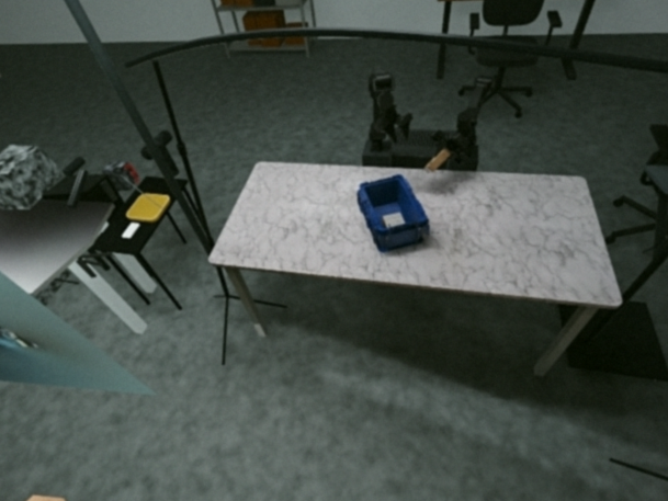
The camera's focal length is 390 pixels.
1. Is the surface at (663, 201) more distant from the camera than 1.1 m? Return a boolean.
True
2. From this vantage point, how far off is the blue storage crate at (381, 193), in meters?
About 1.7 m.
3. between the surface at (470, 160) and the surface at (516, 292) which is further from camera
The more distant is the surface at (470, 160).
4. Depth to the surface at (110, 73), please. Answer in meters.
The surface at (110, 73) sits about 1.7 m away.
5. From where this photo was taken, how far away is the surface at (613, 360), in meters?
The surface at (613, 360) sits about 2.0 m away.
